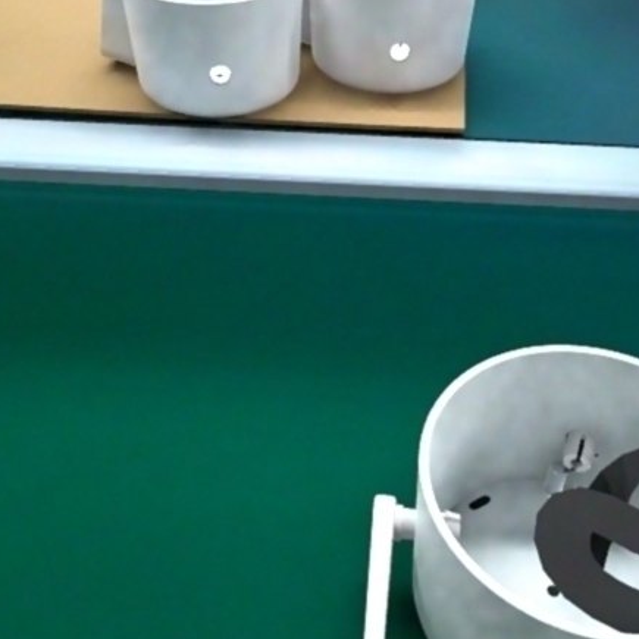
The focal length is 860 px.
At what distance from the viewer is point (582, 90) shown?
0.456 m

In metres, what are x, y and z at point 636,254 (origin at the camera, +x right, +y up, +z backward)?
(0.137, 0.028, -0.370)

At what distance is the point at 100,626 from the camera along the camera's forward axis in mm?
249

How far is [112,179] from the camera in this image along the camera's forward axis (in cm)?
40.3

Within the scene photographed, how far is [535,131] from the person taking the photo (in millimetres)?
426

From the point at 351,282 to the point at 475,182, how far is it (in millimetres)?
84

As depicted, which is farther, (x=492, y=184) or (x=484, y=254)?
(x=492, y=184)

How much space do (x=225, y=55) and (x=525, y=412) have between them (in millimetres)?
229

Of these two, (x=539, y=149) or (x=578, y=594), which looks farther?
(x=539, y=149)

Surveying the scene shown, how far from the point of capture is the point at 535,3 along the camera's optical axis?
0.534 meters

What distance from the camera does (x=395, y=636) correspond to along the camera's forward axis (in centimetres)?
24.7

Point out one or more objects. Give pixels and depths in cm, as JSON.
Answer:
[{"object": "white round container", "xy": [244, 13], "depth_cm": 38.4}, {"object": "plain stick", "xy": [385, 531], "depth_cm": 23.4}]

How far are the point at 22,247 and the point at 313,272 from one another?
126 mm

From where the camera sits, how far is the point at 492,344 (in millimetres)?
330

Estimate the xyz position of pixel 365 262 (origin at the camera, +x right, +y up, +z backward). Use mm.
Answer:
(19, 24, -365)

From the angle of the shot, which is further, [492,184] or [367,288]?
[492,184]

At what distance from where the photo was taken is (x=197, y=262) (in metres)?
0.365

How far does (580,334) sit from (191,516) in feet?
0.540
